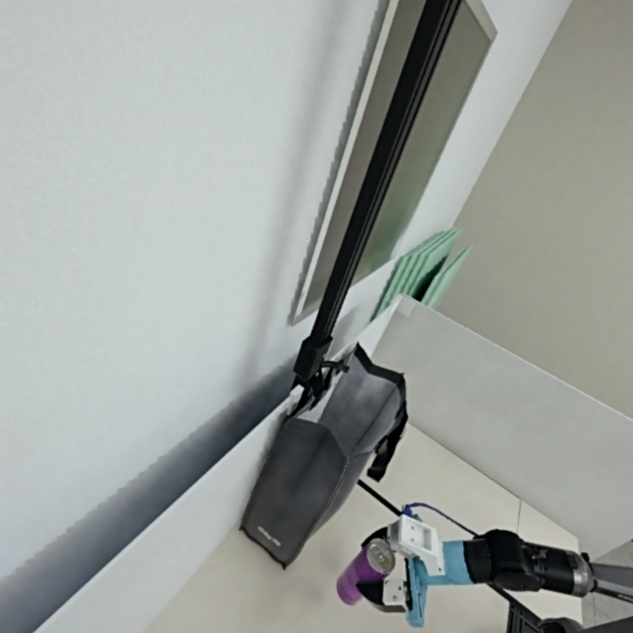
If I'm looking through this camera, how far away is the gray bag located at (292,505)?
Options: 31.5 cm | 15.0 cm | 66.3 cm | 7.1 cm
66.3 cm
Using depth, how far is the gray bag located at (292,505) from point (616,97)?
Options: 386.7 cm | 199.5 cm | 749.3 cm
199.5 cm
How far away does the beverage can located at (366,563) sit from the point where this was shot?
Options: 8.6 cm | 16.4 cm | 59.6 cm | 31.3 cm
59.6 cm
Could you estimate how far point (188,477) is from the camera?
Options: 70.4 cm | 366.7 cm | 122.0 cm | 211.5 cm
70.4 cm
What distance is there between point (327,383) and the beverage can located at (366,563)?
Options: 16.4 cm | 32.3 cm
32.3 cm
